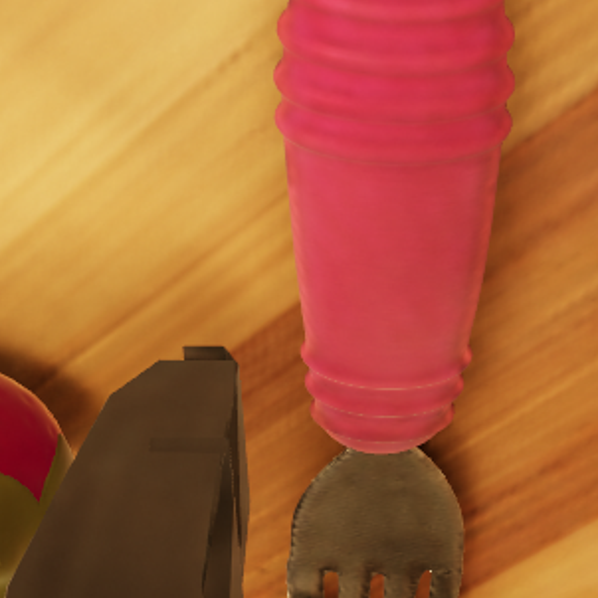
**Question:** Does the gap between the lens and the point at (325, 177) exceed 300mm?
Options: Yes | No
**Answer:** No

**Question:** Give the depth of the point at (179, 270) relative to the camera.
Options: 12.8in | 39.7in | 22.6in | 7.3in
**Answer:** 7.3in

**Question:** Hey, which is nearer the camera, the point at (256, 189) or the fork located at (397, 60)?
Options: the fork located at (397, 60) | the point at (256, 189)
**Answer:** the fork located at (397, 60)

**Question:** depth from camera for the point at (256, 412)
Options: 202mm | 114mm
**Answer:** 202mm

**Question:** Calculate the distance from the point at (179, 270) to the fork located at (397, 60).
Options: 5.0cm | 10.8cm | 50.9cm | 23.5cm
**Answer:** 5.0cm

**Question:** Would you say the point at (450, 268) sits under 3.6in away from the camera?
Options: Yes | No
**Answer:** No

